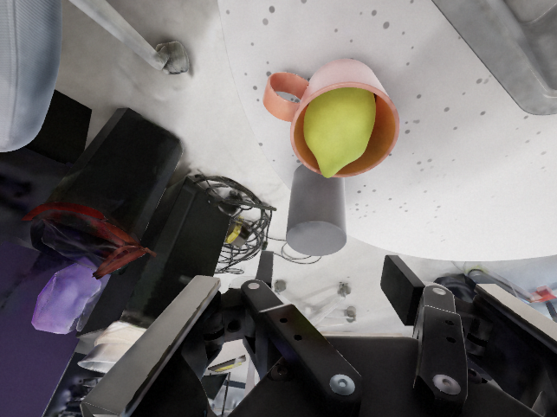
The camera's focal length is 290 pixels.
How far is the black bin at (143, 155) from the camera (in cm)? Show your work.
True size ≈ 44.7 cm
Edges: (68, 261), (176, 135)
Apparent size = √((176 − 68)² + (261 − 135)²) = 166 px
Depth = focal length × true size / apparent size = 290 × 44.7 / 166 = 78.1 cm
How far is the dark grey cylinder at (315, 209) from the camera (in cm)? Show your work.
True size ≈ 4.0 cm
Edges: (288, 209), (345, 209)
Apparent size = 345 − 288 = 57 px
Depth = focal length × true size / apparent size = 290 × 4.0 / 57 = 20.4 cm
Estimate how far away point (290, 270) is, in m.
1.523
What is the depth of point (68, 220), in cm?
58.9
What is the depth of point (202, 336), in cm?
10.2
